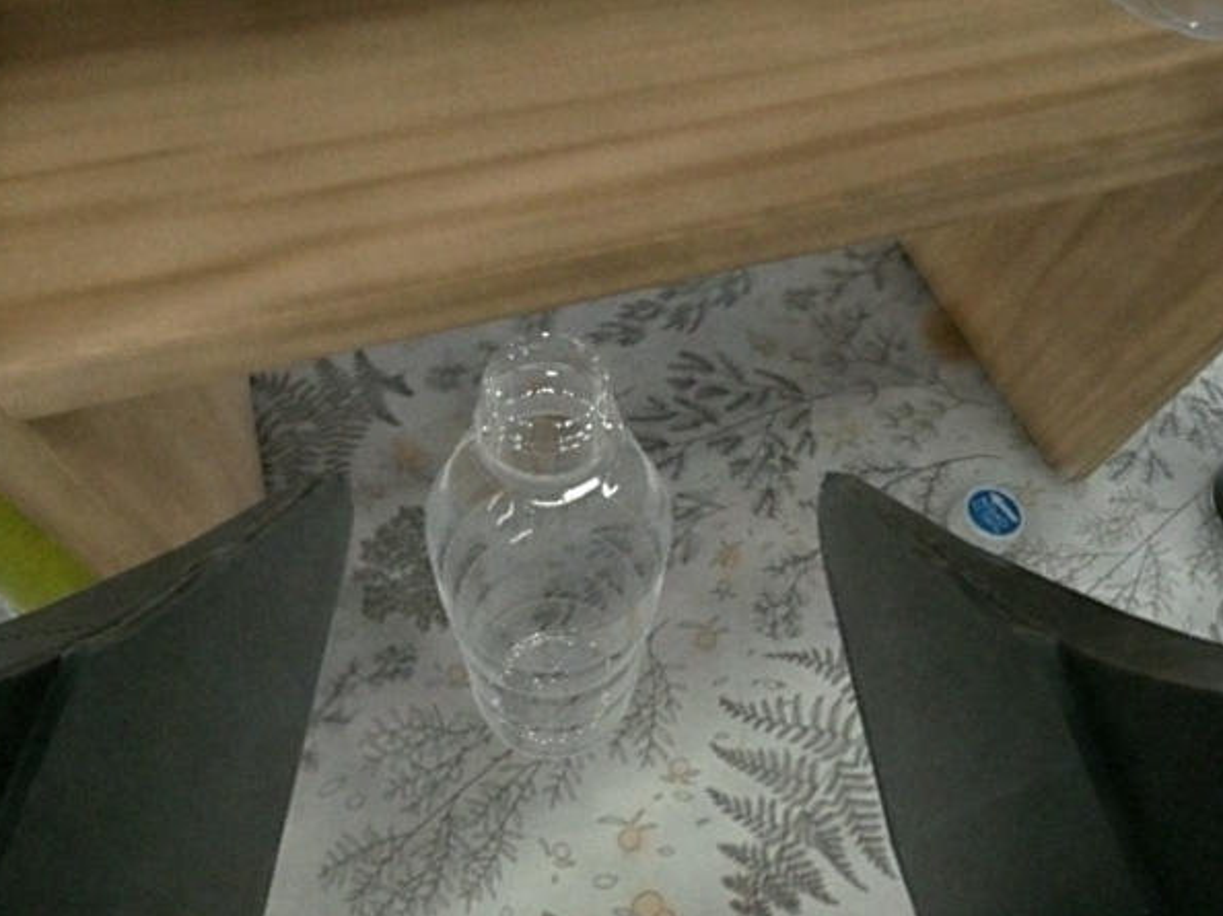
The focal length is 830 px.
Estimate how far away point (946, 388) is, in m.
0.43
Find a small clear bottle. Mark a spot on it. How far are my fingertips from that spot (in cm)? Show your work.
Where the fingertips would meet: pixel (582, 442), depth ~ 14.2 cm
Small clear bottle: pixel (556, 593), depth ~ 19.3 cm
Forward = object depth - fingertip depth = 19.3 - 14.2 = 5.1 cm
Right of the fingertips ~ -0.7 cm
Down from the fingertips ~ 3.1 cm
Distance = sqrt(forward**2 + right**2 + down**2) = sqrt(5.1**2 + (-0.7)**2 + 3.1**2) = 6.0 cm
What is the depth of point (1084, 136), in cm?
20.1
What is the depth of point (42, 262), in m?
0.17
